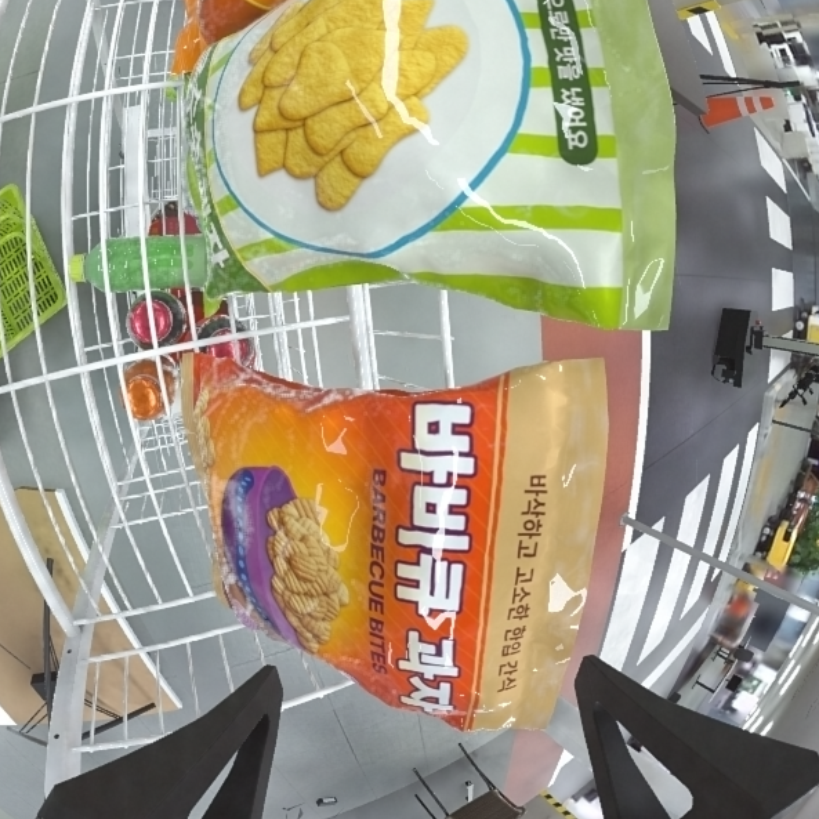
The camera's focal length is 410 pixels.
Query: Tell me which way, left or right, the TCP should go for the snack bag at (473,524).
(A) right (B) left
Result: A
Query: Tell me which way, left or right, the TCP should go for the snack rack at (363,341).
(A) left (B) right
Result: A
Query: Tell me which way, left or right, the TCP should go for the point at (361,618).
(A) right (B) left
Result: B
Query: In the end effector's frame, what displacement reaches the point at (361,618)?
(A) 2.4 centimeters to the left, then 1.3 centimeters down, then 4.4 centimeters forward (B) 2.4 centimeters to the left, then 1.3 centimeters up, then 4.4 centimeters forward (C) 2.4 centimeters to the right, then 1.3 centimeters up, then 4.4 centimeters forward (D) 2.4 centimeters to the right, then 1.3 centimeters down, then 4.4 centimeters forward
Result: A
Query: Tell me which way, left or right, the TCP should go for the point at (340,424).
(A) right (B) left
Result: B
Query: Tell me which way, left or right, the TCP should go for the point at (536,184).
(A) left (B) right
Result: B
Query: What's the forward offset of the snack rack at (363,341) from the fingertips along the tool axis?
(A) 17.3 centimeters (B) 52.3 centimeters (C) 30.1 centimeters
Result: A
